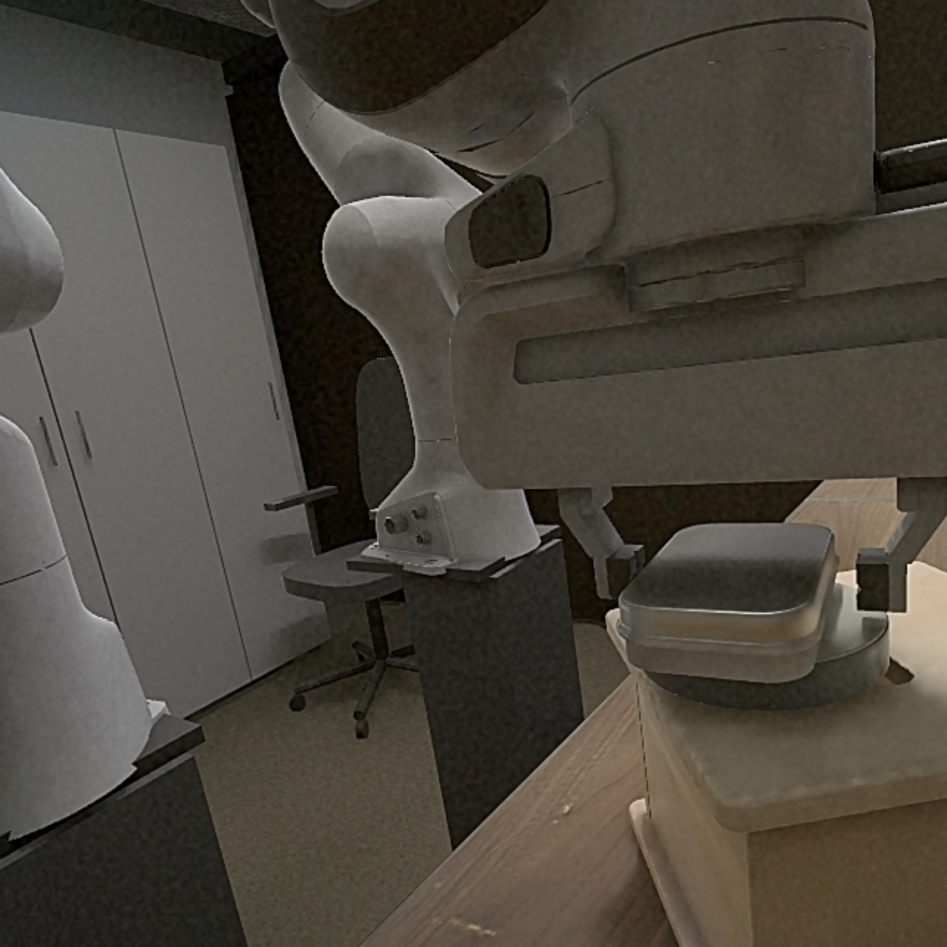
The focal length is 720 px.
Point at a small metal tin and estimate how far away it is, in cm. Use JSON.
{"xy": [685, 660], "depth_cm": 22.3}
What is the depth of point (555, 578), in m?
0.87
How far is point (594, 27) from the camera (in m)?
0.20
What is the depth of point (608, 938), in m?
0.29
